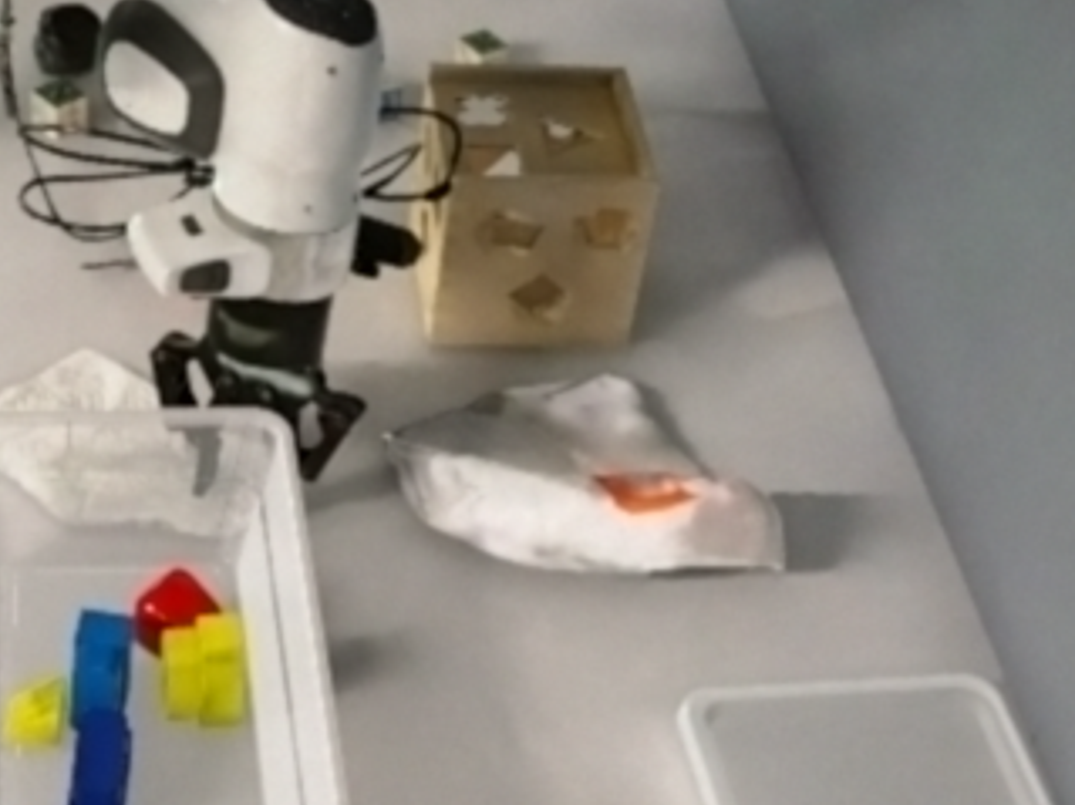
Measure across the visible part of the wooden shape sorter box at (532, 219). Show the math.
Physical size ≈ 19.6 cm
Opposite edges: (529, 343), (538, 64)
Size in pixels = sqrt((538 - 529)^2 + (343 - 64)^2) = 279 px
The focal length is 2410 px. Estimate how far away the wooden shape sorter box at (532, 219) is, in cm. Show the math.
Distance = focal length * physical size / size in pixels = 2410 * 19.6 / 279 = 169.3 cm
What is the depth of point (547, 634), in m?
1.482
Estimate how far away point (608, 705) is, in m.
1.442
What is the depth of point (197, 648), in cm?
136.5
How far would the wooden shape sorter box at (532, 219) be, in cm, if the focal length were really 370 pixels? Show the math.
Distance = focal length * physical size / size in pixels = 370 * 19.6 / 279 = 26.0 cm
